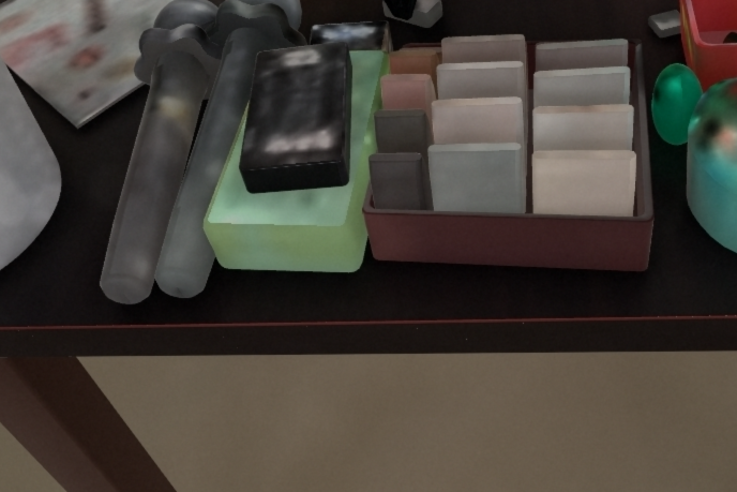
the tea sachet at (606, 173) real-world length	1.9 inches
the black flat case at (318, 119) - width	2.4 inches
distant one of the tea sachet at (606, 173), the black flat case at (318, 119)	the black flat case
